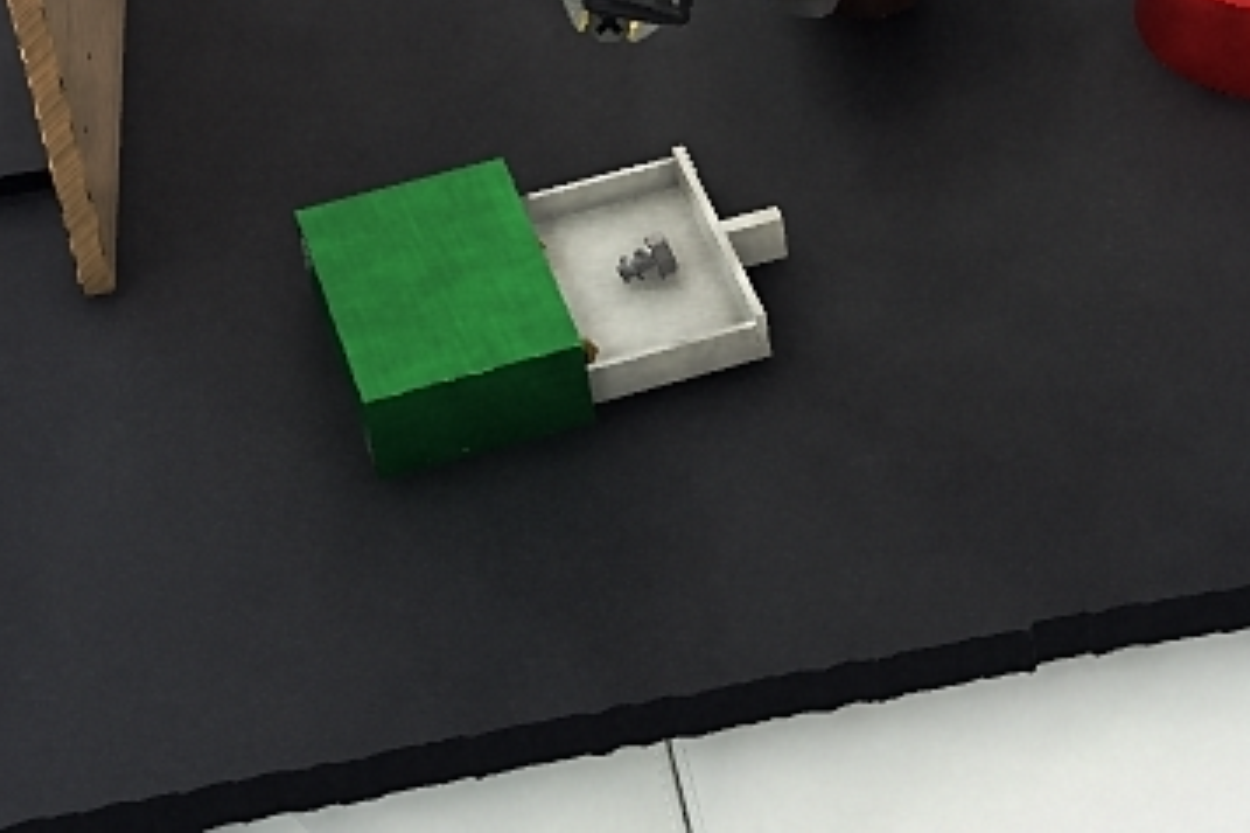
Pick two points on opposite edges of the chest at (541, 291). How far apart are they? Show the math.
Physical size ≈ 17.4 cm
Opposite edges: (333, 347), (784, 226)
Size in pixels = √((784 - 333)² + (347 - 226)²) = 467 px
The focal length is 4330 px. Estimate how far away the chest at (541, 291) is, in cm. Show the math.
Depth = focal length × physical size / size in pixels = 4330 × 17.4 / 467 = 161.3 cm
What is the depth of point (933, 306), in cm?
158.9
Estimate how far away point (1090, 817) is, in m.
1.392
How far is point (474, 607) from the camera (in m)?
1.475
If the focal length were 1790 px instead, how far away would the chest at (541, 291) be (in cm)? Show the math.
Depth = focal length × physical size / size in pixels = 1790 × 17.4 / 467 = 66.7 cm
